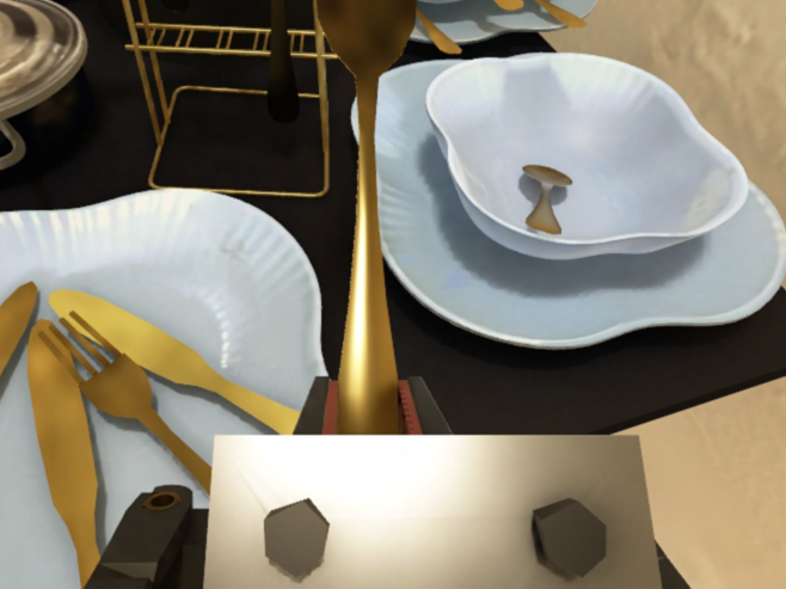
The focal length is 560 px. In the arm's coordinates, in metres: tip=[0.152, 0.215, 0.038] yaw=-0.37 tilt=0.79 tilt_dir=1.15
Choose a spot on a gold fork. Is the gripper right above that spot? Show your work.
Gold fork: at (131, 387)
Spot straight below the gripper: (356, 479)
Error right in the picture: about -0.103 m
Error up in the picture: about 0.042 m
Picture right, in the arm's axes = (cos(yaw), sin(yaw)) = (cos(-0.37), sin(-0.37)) = (0.932, -0.362)
Picture up, in the arm's axes = (-sin(yaw), cos(yaw)) = (0.362, 0.932)
Move = error right * picture right + error up * picture up = -0.103 * (0.932, -0.362) + 0.042 * (0.362, 0.932) = (-0.081, 0.076) m
Target = tip + move = (0.152, 0.215) + (-0.081, 0.076) = (0.071, 0.291) m
Distance to move = sqrt((-0.081)^2 + 0.076^2) = 0.111 m
Lined up (within 0.02 m)? 0.111 >= 0.02, so no
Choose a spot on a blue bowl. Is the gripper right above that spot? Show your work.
Blue bowl: at (620, 161)
Spot straight below the gripper: (356, 479)
Error right in the picture: about 0.182 m
Error up in the picture: about 0.213 m
Picture right, in the arm's axes = (cos(yaw), sin(yaw)) = (cos(-0.37), sin(-0.37)) = (0.932, -0.362)
Picture up, in the arm's axes = (-sin(yaw), cos(yaw)) = (0.362, 0.932)
Move = error right * picture right + error up * picture up = 0.182 * (0.932, -0.362) + 0.213 * (0.362, 0.932) = (0.247, 0.133) m
Target = tip + move = (0.152, 0.215) + (0.247, 0.133) = (0.399, 0.348) m
Distance to move = sqrt(0.247^2 + 0.133^2) = 0.281 m
Lined up (within 0.02 m)? 0.281 >= 0.02, so no
